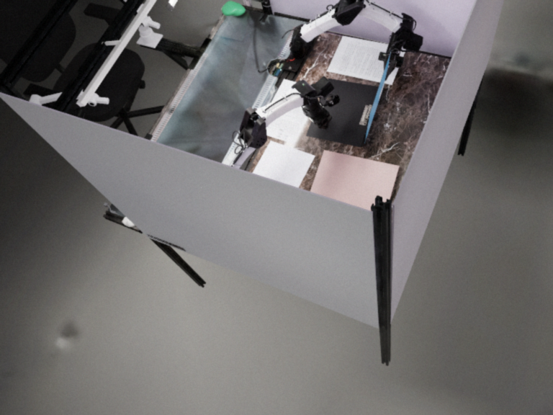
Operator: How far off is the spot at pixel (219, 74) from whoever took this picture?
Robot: 8.0 feet
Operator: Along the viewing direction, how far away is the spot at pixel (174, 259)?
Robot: 8.0 feet
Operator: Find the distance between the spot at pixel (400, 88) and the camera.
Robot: 7.3 feet
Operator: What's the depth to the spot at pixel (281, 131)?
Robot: 7.4 feet
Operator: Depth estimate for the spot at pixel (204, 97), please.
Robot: 7.9 feet
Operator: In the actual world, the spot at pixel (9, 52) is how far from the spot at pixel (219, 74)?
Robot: 3.8 feet
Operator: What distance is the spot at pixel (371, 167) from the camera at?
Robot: 6.8 feet
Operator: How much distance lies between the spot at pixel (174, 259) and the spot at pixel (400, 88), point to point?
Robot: 4.1 feet
